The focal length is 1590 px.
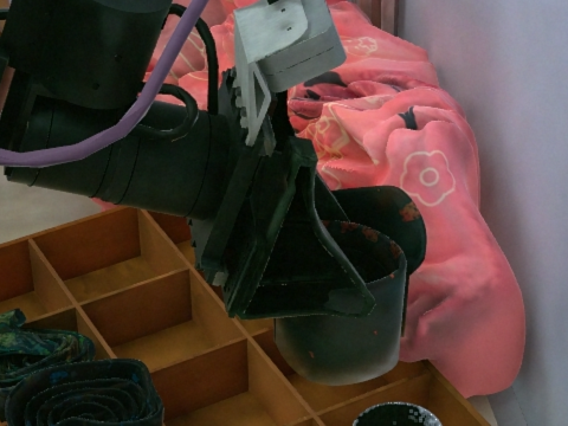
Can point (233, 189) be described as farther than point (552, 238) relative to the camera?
No

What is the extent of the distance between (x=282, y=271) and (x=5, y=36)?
0.19 metres

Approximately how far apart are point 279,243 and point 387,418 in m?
0.27

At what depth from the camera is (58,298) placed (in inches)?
42.22

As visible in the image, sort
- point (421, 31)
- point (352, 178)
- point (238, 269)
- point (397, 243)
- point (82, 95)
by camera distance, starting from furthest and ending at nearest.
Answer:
point (421, 31) > point (352, 178) > point (397, 243) > point (238, 269) > point (82, 95)

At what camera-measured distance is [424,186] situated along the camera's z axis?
0.97m

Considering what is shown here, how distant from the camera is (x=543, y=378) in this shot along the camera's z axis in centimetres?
99.0

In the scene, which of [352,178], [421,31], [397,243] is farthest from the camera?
[421,31]

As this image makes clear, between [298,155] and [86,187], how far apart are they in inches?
4.38

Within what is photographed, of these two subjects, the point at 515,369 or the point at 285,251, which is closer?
the point at 285,251

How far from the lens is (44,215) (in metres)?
1.21

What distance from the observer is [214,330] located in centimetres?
106.3

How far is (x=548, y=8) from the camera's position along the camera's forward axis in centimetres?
90.8

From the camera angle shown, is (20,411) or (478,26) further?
(478,26)

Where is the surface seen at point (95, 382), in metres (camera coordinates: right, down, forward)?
(-0.112, 0.101, 0.946)

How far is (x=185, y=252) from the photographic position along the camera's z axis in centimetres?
116.1

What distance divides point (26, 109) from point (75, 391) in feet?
0.75

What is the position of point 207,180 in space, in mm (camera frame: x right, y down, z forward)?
(-39, -17, 810)

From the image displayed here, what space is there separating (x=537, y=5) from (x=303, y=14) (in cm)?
20.5

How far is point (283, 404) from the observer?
989 mm

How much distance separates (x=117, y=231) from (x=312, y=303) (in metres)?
0.32

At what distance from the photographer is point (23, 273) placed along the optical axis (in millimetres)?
1114

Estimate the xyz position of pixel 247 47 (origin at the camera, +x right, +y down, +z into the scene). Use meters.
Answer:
(-0.018, -0.080, 0.775)
